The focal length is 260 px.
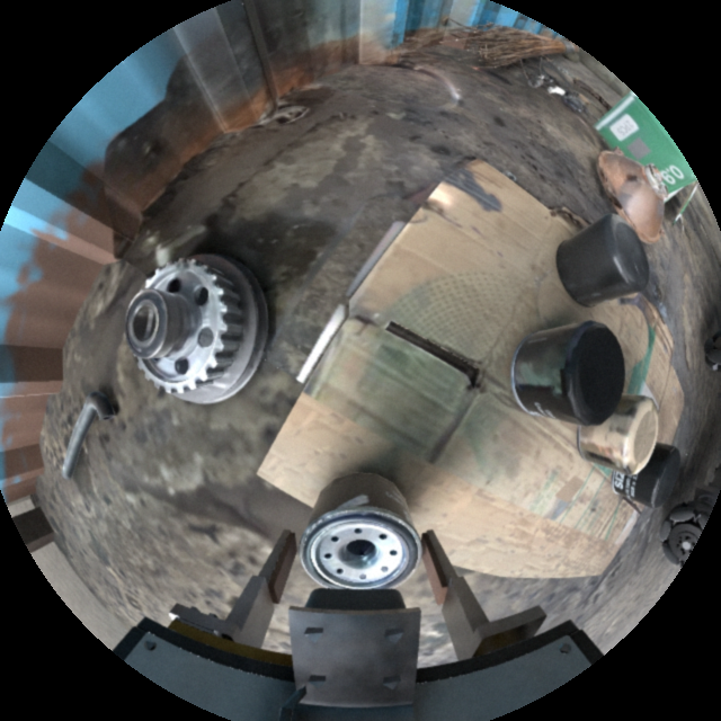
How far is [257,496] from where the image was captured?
0.176 meters

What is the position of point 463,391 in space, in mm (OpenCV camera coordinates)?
(72, 22, 174)

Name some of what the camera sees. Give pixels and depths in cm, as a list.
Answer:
- rusty headlight bowl (619, 211): 17.0 cm
- grey gear pulley (190, 318): 13.4 cm
- black oil filter (377, 519): 11.4 cm

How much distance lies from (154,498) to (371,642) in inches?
10.15

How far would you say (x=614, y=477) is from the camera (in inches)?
6.49

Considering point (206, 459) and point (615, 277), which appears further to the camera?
point (206, 459)

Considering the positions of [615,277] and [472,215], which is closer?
[615,277]

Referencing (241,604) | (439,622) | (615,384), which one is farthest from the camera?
(439,622)

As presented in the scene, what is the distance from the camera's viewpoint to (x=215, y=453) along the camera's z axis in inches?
6.97

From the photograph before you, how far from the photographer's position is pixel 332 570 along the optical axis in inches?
4.58

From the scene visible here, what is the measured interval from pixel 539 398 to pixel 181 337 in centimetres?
22.2

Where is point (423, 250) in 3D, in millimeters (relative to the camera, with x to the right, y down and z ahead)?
(46, -81, 179)

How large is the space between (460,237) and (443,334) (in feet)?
0.263

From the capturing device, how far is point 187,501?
0.575 ft

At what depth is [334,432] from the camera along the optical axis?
0.174 meters

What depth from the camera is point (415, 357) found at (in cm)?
17.5

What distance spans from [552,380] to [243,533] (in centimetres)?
25.5

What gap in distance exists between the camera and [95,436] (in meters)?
0.177
